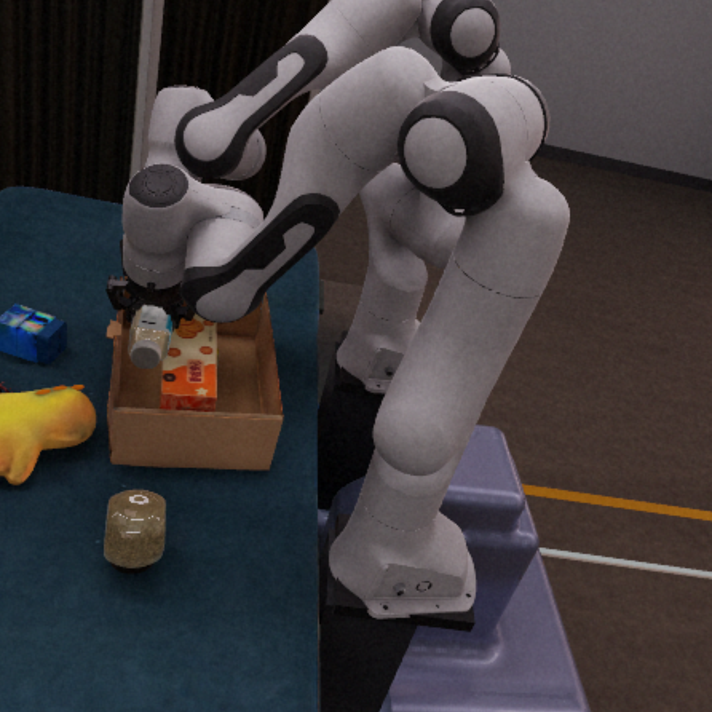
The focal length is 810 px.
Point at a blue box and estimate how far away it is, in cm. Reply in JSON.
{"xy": [31, 331], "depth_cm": 135.2}
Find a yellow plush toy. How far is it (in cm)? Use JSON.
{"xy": [51, 412], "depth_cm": 119.4}
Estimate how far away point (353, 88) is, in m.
0.855
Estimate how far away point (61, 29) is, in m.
1.963
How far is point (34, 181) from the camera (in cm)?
212.3
